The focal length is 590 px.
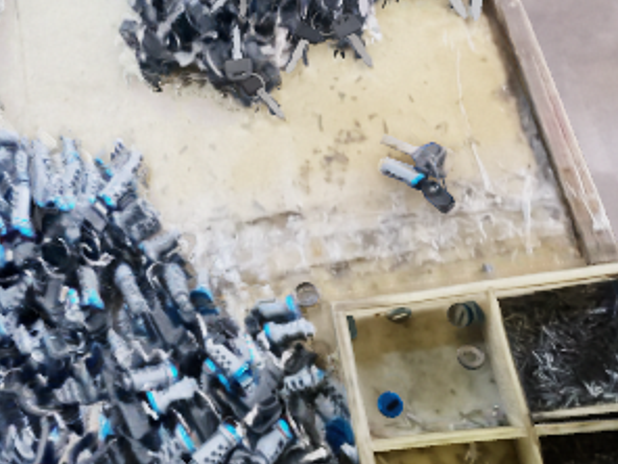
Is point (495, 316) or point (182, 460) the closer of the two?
point (182, 460)

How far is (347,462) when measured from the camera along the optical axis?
1.227 feet

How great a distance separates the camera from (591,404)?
1.299 feet

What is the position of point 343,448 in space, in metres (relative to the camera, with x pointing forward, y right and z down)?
(0.387, 0.018, 0.132)

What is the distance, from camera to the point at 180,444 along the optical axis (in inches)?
13.22

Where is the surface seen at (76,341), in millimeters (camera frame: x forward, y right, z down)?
(398, -162, 77)

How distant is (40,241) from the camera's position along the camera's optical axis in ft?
1.24

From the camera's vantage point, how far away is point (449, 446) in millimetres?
396

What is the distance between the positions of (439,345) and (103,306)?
8.76 inches

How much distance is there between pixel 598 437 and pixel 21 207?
0.40 metres

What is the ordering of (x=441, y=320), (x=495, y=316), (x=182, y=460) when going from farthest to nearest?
(x=441, y=320) > (x=495, y=316) > (x=182, y=460)

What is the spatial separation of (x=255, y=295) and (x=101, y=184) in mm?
140

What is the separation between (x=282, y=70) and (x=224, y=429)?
281mm

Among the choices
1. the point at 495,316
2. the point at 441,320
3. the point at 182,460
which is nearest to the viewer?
the point at 182,460

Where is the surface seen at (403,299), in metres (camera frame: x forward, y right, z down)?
(0.384, 0.055, 0.040)

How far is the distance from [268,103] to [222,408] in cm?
23.5

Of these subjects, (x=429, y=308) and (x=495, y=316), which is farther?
(x=429, y=308)

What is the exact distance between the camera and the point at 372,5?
0.48 meters

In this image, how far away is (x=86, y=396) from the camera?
35.0cm

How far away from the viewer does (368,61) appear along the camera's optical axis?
0.47 m

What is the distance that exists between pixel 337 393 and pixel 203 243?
0.14 metres

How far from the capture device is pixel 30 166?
1.470 ft
